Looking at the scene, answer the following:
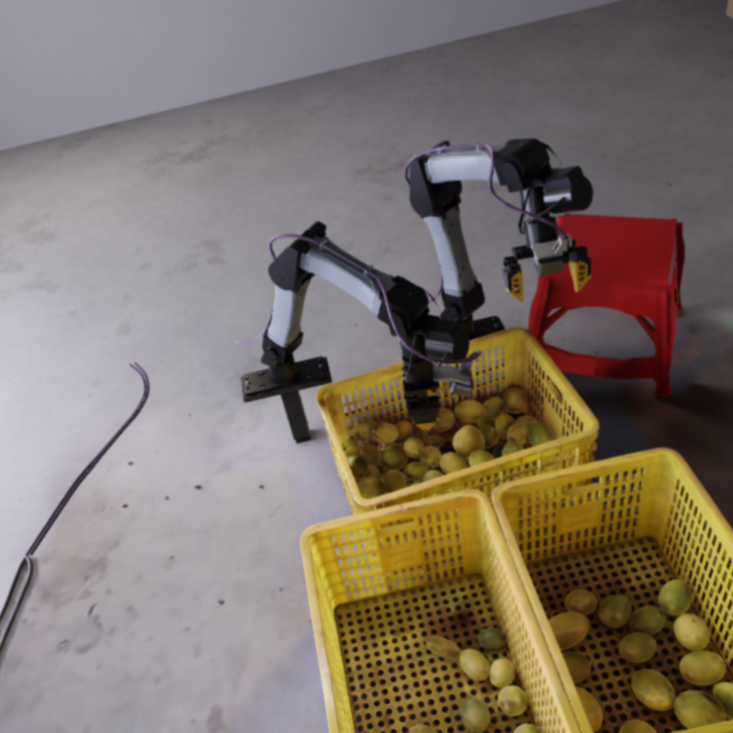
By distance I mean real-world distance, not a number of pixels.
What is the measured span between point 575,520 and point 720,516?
274 mm

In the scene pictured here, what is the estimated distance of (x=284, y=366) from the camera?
172.9 cm

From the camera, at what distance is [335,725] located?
1.120m

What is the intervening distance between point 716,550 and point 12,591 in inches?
57.30

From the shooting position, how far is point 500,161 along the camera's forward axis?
1.364 m

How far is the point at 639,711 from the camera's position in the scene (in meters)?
1.328

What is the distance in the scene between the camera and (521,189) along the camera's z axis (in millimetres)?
1358

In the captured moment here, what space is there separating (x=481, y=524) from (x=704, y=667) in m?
0.432

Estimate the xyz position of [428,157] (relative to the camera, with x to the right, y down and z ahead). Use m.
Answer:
(0.119, -0.405, 1.499)

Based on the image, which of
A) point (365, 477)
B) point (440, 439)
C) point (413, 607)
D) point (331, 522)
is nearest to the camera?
point (331, 522)

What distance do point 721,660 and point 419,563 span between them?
1.774 ft

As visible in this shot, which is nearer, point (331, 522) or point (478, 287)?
point (331, 522)

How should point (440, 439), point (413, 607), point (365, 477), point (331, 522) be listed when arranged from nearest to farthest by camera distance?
point (331, 522), point (413, 607), point (365, 477), point (440, 439)

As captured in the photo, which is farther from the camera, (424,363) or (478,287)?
(478,287)

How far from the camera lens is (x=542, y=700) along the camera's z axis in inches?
48.38

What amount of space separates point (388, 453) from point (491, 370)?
1.007 feet

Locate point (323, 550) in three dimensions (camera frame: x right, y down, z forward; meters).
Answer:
(-0.081, 0.346, 1.426)

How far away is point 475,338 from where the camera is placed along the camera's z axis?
5.855ft

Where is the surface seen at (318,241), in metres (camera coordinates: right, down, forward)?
(-0.088, -0.228, 1.403)

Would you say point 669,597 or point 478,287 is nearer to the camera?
point 669,597

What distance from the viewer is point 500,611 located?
1.449 metres

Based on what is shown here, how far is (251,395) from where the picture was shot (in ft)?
5.777

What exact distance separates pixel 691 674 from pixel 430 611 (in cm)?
46.6
